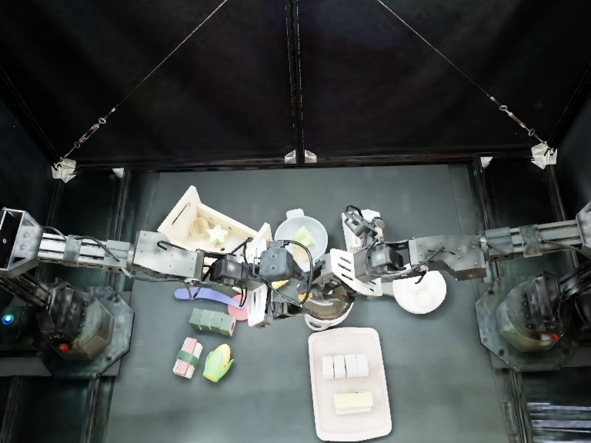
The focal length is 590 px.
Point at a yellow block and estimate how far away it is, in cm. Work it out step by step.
Position in the image: (342, 401)
Opposite edges: (334, 401), (372, 398)
Apparent size = √((372 − 334)² + (401 − 398)²) = 38 px
Real size ≈ 7.4 cm
Distance = focal length × real size ÷ apparent size = 590 × 7.4 ÷ 38 = 114.9 cm
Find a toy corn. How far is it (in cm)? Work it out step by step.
Position in the image: (212, 368)
Opposite edges: (210, 376), (219, 349)
Apparent size = √((219 − 210)² + (376 − 349)²) = 28 px
Real size ≈ 5.7 cm
Distance = focal length × real size ÷ apparent size = 590 × 5.7 ÷ 28 = 120.1 cm
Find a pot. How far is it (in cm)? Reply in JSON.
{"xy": [323, 326], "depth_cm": 122.2}
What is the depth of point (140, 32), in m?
1.103
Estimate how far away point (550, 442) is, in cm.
114.2
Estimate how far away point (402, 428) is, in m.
1.166
